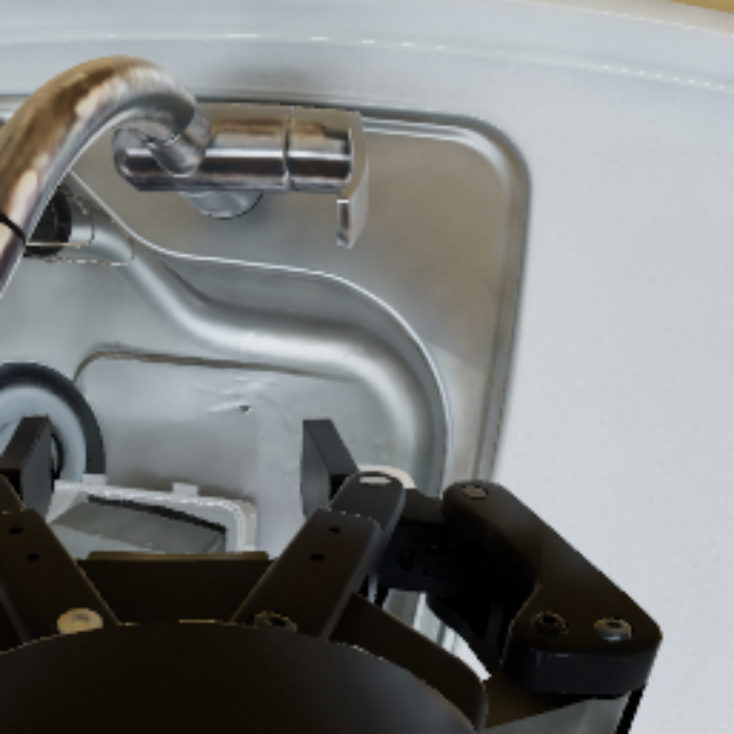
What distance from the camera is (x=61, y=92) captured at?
0.248 m

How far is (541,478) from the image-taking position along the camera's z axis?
1.425 ft

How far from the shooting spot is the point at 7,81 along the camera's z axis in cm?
48.8

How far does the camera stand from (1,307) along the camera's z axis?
68.6 cm

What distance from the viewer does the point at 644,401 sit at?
0.433 m

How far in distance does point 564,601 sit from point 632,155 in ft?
1.289

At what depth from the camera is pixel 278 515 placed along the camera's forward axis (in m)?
0.639

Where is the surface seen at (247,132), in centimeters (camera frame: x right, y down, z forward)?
(-5.9, -12.0, 38.1)

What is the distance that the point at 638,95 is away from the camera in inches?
17.63

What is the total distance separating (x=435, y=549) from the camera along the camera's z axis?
14.8 cm

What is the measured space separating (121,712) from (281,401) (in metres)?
0.600

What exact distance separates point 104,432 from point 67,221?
8.30 inches

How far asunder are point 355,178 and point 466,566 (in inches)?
9.00

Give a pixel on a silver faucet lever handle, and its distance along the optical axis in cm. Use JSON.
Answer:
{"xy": [327, 132], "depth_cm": 37.7}

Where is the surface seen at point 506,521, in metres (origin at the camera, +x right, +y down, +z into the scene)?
(0.026, 0.027, 0.137)
